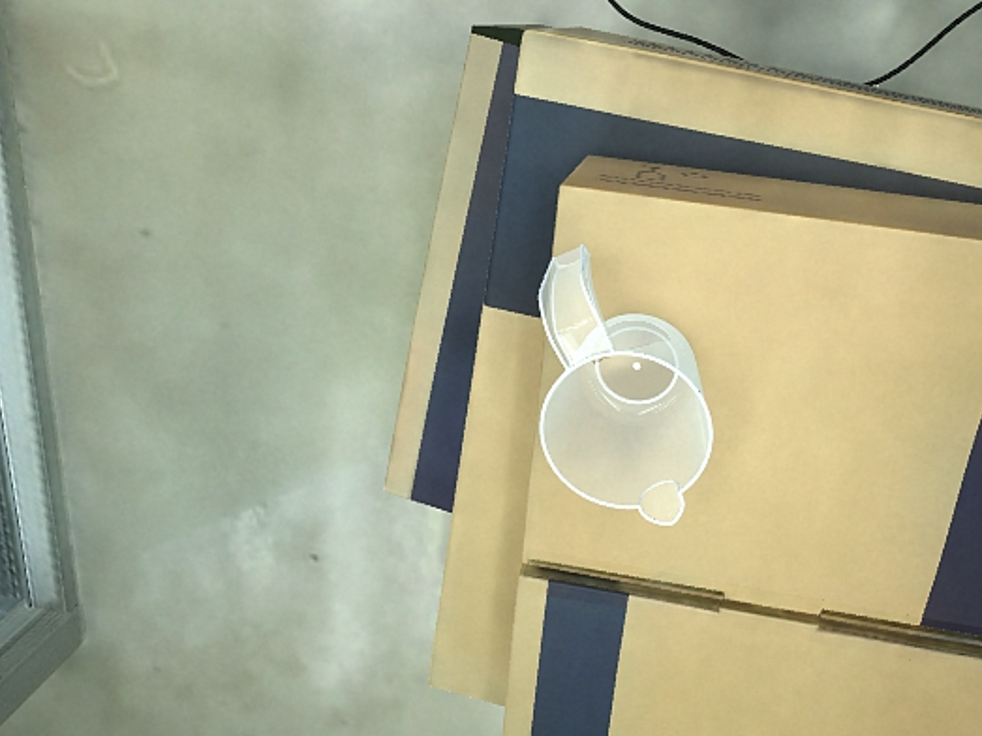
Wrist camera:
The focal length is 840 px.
Prompt: How much further along its pointing direction must the tool tip go to reach the level of the clear plastic cup near [614, 453]?
[1] 0.36m [2] 0.18m
Response: [1]

Prompt: Could you tell me how far to the left or right the spot at [703, 218] is from the fingers?
[1] 0.06m right [2] 0.06m left
Response: [1]

Prompt: Tell me the sideways distance I'd have to cover to line up with the spot at [789, 216].
[1] 0.11m right [2] 0.11m left
Response: [1]

Prompt: Tell the distance of the fingers tips to the spot at [601, 203].
[1] 0.39m [2] 0.64m
Response: [1]

Prompt: Along the tool's pointing axis, how far past the tip is the spot at [703, 218]?
[1] 1.69m [2] 0.39m [3] 0.18m [4] 0.81m
Response: [2]

Prompt: Relative to the TCP, is the clear plastic cup near [614, 453] off to the right?
[1] Yes [2] No
Response: [1]

Prompt: How far in front of the tool tip does the spot at [789, 216] sit along the approach axis, ignoring sideways offset?
[1] 0.38m [2] 1.79m [3] 0.82m
Response: [1]

